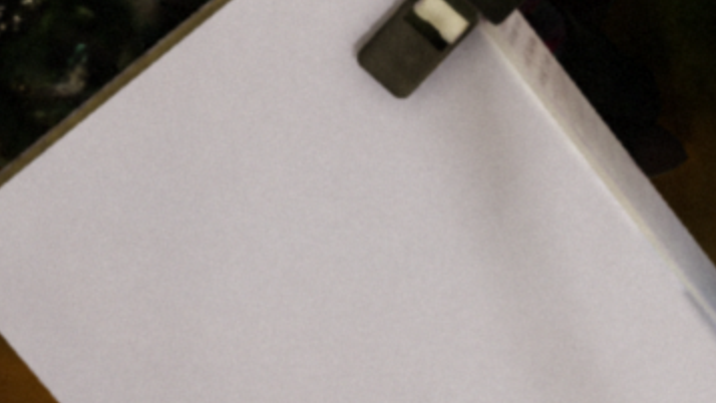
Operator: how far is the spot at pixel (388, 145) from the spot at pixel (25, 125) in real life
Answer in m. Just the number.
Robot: 1.54
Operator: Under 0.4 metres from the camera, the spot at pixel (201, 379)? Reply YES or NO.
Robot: NO
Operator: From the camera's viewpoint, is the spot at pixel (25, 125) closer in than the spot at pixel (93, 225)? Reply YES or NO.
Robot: NO
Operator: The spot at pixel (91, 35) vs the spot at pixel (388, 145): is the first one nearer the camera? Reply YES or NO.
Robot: NO
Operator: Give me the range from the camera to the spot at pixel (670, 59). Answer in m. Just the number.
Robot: 2.52
